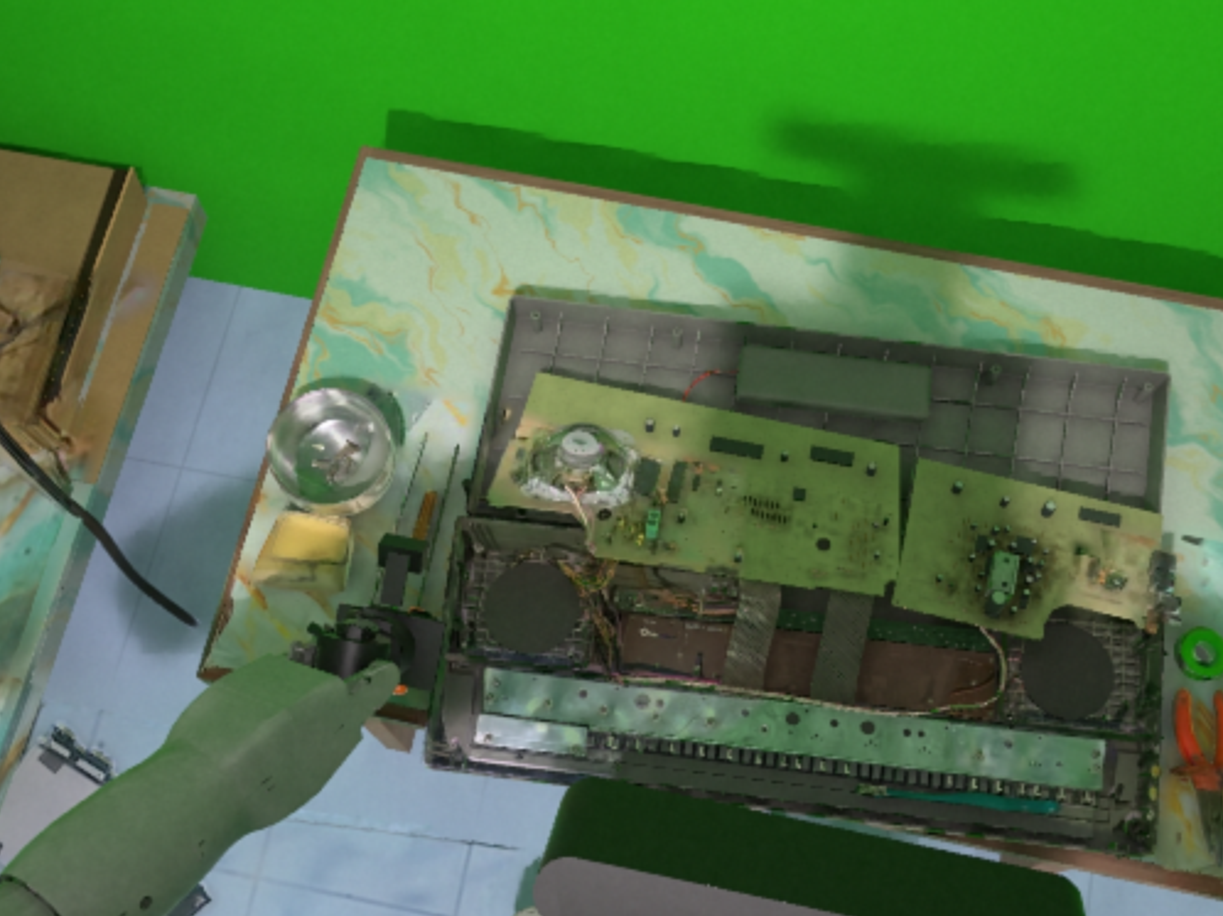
**How long is it, the large green circuit board located at (774, 480)? Answer in feet. Leave out the unit.**
1.3

**I need the width of the pale yellow block located at (315, 558). Answer in feet. Leave out the unit.**
0.3

**Determine whether the silver metal bowl located at (293, 462) is narrower than 0.7ft. True or false?**
True.

**Along its longest axis, how long is the green circuit board located at (1010, 551)? Answer in feet. Leave out the unit.**
0.8

